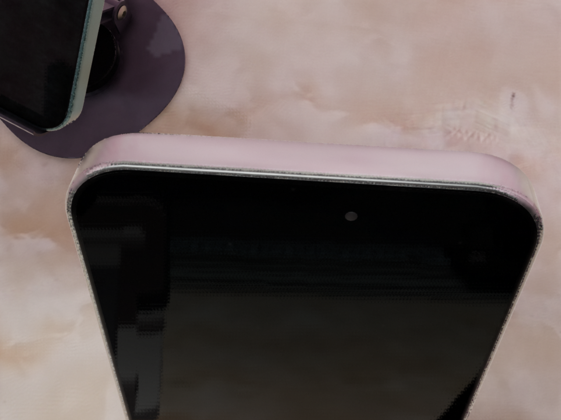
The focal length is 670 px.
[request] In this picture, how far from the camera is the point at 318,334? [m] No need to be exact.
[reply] approx. 0.12 metres
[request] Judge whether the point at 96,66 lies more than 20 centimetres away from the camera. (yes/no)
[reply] yes
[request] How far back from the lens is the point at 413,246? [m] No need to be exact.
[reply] approx. 0.10 metres
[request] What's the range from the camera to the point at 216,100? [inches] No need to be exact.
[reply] approx. 11 inches
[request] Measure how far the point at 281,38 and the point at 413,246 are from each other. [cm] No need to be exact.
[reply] approx. 21 centimetres
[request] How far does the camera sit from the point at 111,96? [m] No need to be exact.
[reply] approx. 0.28 metres
